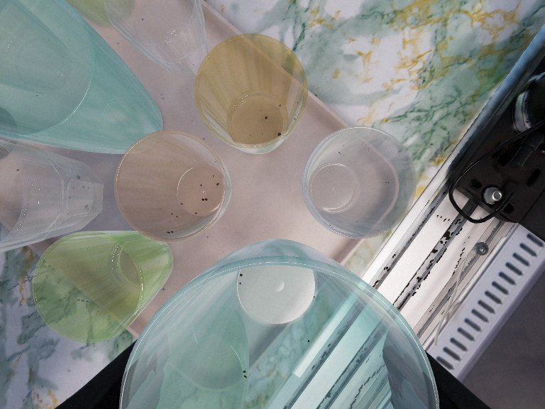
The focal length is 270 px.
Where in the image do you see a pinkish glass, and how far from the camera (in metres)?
[168, 208], 0.232 metres

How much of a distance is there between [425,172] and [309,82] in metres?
0.140

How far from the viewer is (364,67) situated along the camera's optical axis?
25.4 cm

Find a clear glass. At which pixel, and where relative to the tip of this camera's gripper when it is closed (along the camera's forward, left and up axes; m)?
(351, 174), offset (0.153, -0.071, 0.077)

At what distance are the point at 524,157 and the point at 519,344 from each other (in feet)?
0.578

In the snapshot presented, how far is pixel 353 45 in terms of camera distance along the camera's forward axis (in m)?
0.254

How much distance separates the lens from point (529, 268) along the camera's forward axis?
0.254 m

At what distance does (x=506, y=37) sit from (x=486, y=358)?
303mm

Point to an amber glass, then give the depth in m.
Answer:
(238, 89), 0.232 m

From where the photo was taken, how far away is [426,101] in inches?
10.02

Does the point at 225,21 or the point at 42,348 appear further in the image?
the point at 42,348

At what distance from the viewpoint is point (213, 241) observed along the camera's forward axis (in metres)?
0.255

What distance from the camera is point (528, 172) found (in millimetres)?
238

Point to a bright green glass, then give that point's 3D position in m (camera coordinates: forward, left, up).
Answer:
[101, 296], at (0.223, 0.142, -0.076)

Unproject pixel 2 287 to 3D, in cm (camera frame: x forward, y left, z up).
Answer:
(26.0, 26.1, -8.0)

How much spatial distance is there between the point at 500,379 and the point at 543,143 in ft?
0.725

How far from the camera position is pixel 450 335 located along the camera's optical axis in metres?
0.256

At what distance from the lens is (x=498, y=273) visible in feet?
0.835

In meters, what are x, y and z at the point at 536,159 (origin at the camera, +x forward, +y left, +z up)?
(0.238, -0.233, 0.040)
